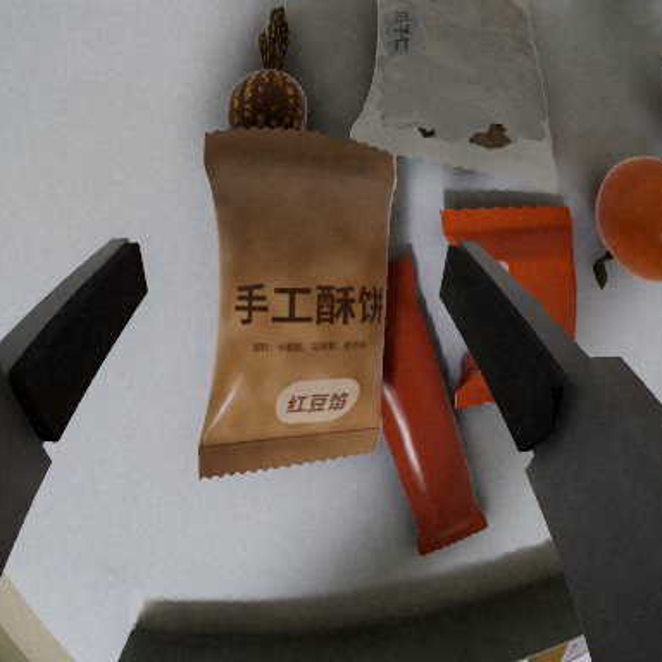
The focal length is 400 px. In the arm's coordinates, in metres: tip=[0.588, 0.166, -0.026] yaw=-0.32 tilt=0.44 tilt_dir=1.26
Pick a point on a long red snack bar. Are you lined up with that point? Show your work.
Long red snack bar: at (418, 449)
Going straight down, the gripper lands at: (294, 266)
Error right in the picture ≈ 0.041 m
Error up in the picture ≈ -0.058 m
Picture right, in the arm's axes = (cos(yaw), sin(yaw)) = (cos(-0.32), sin(-0.32)) = (0.949, -0.315)
Picture up, in the arm's axes = (-sin(yaw), cos(yaw)) = (0.315, 0.949)
Move = error right * picture right + error up * picture up = 0.041 * (0.949, -0.315) + (-0.058) * (0.315, 0.949) = (0.021, -0.068) m
Target = tip + move = (0.588, 0.166) + (0.021, -0.068) = (0.609, 0.098) m
Distance to move = sqrt(0.021^2 + (-0.068)^2) = 0.071 m
Lined up (within 0.02 m)? 0.071 >= 0.02, so no
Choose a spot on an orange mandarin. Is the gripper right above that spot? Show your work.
Orange mandarin: at (659, 224)
Going straight down, the gripper lands at: (294, 266)
Error right in the picture ≈ 0.113 m
Error up in the picture ≈ 0.019 m
Picture right, in the arm's axes = (cos(yaw), sin(yaw)) = (cos(-0.32), sin(-0.32)) = (0.949, -0.315)
Picture up, in the arm's axes = (-sin(yaw), cos(yaw)) = (0.315, 0.949)
Move = error right * picture right + error up * picture up = 0.113 * (0.949, -0.315) + 0.019 * (0.315, 0.949) = (0.113, -0.018) m
Target = tip + move = (0.588, 0.166) + (0.113, -0.018) = (0.701, 0.148) m
Distance to move = sqrt(0.113^2 + (-0.018)^2) = 0.114 m
Lined up (within 0.02 m)? 0.114 >= 0.02, so no
